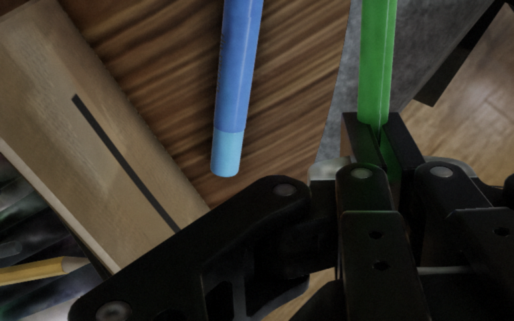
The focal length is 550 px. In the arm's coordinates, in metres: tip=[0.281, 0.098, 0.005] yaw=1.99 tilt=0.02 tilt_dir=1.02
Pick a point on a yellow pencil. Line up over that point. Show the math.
Yellow pencil: pixel (49, 269)
Going straight down, the gripper lands at: (329, 46)
Gap right in the picture ≈ -0.132 m
Gap up in the picture ≈ -0.079 m
Picture right, in the arm's axes = (cos(yaw), sin(yaw)) = (cos(1.99), sin(1.99)) = (-0.407, 0.913)
Picture up, in the arm's axes = (-sin(yaw), cos(yaw)) = (-0.913, -0.407)
Move = gap right × picture right + gap up × picture up = -0.132 × (-0.407, 0.913) + (-0.079) × (-0.913, -0.407) = (0.126, -0.088) m
Goal = tip + move = (0.281, 0.098) + (0.126, -0.088) = (0.407, 0.010) m
Distance to move = √(0.126² + (-0.088)²) = 0.154 m
Lined up already (within 0.02 m)? 0.154 ≥ 0.02, so no
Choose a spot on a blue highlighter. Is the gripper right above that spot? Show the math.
Blue highlighter: pixel (240, 28)
Going straight down, the gripper lands at: (329, 46)
Gap right in the picture ≈ -0.041 m
Gap up in the picture ≈ 0.015 m
Picture right, in the arm's axes = (cos(yaw), sin(yaw)) = (cos(1.99), sin(1.99)) = (-0.407, 0.913)
Picture up, in the arm's axes = (-sin(yaw), cos(yaw)) = (-0.913, -0.407)
Move = gap right × picture right + gap up × picture up = -0.041 × (-0.407, 0.913) + 0.015 × (-0.913, -0.407) = (0.003, -0.044) m
Goal = tip + move = (0.281, 0.098) + (0.003, -0.044) = (0.284, 0.054) m
Distance to move = √(0.003² + (-0.044)²) = 0.044 m
Lined up (within 0.02 m)? 0.044 ≥ 0.02, so no
